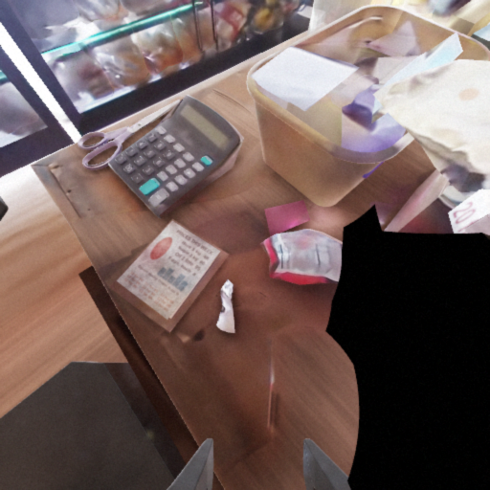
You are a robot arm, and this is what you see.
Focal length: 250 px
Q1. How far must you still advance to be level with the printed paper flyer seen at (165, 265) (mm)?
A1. 182 millimetres more.

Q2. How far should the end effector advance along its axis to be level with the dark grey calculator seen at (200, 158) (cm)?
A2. Roughly 23.1 centimetres.

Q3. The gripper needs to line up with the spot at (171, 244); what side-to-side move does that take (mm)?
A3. Just about 91 millimetres to the left.

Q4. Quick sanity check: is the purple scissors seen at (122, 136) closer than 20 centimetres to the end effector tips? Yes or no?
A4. No.

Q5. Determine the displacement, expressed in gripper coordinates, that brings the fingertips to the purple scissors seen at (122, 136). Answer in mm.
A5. Go 182 millimetres to the left, 230 millimetres up and 267 millimetres forward.

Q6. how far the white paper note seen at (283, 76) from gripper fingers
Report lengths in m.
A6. Looks like 0.294 metres.

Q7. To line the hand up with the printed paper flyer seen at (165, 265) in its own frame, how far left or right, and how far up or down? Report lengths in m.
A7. Aligning the claw with the printed paper flyer seen at (165, 265) in the gripper frame takes 0.095 metres to the left and 0.054 metres up.

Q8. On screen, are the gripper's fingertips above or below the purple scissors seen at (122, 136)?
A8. In the photo, the gripper's fingertips are below the purple scissors seen at (122, 136).

